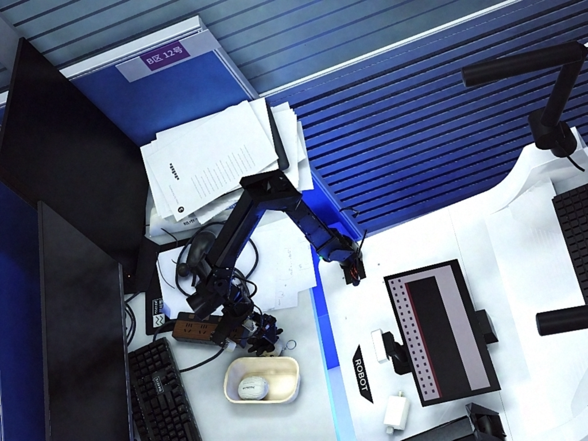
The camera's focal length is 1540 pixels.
Prompt: Range to the large black monitor at (x=74, y=391)?
Response: About 11.0ft

Prompt: How much distance separates the camera from the white power adapter at (x=399, y=418)?
Response: About 11.2ft

Prompt: Give me the depth of pixel (x=185, y=90).
Response: About 12.5ft

Prompt: How far apart are the large black monitor at (x=74, y=391) and the white power adapter at (x=399, y=418) in real space, point to point?
Response: About 2.4ft

